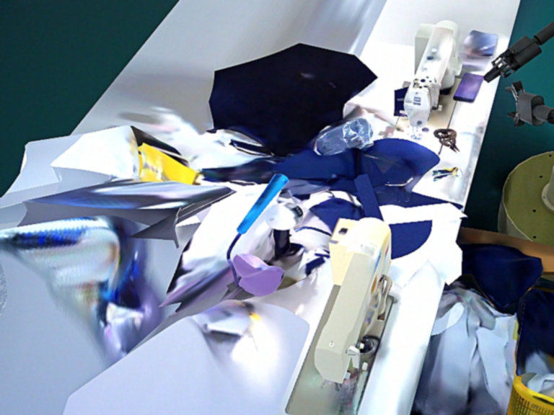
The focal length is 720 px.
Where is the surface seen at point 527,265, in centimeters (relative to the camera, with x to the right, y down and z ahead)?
(79.9, 18.5, 228.6)

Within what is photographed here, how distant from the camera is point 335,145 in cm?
249.3

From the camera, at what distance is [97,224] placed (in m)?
2.183

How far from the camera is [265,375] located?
1862mm

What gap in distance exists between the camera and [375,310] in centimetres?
206.1

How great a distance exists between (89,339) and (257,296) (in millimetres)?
503

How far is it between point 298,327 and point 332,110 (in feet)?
3.069

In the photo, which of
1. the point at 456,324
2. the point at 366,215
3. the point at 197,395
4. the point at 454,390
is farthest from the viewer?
the point at 366,215

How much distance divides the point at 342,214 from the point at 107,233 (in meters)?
0.726

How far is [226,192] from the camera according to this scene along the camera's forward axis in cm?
216.3

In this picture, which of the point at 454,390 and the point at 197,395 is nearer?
the point at 197,395

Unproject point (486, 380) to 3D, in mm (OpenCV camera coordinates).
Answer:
(586, 485, 2006)

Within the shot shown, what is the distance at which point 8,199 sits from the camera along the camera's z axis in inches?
98.69

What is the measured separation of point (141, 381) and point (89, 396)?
13.3 cm

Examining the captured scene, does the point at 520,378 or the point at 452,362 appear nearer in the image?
the point at 452,362

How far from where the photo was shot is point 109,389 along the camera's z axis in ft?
5.890

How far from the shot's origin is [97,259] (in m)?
2.085

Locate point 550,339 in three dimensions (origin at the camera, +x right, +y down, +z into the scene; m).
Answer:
(0.823, 0.398, 2.158)

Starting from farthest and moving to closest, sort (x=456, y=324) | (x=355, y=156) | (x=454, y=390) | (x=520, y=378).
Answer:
(x=520, y=378) → (x=355, y=156) → (x=456, y=324) → (x=454, y=390)

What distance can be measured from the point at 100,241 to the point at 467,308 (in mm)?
1121

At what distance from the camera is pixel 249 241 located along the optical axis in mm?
2120

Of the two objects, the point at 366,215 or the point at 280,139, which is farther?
the point at 280,139

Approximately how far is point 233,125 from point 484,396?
1.279 metres
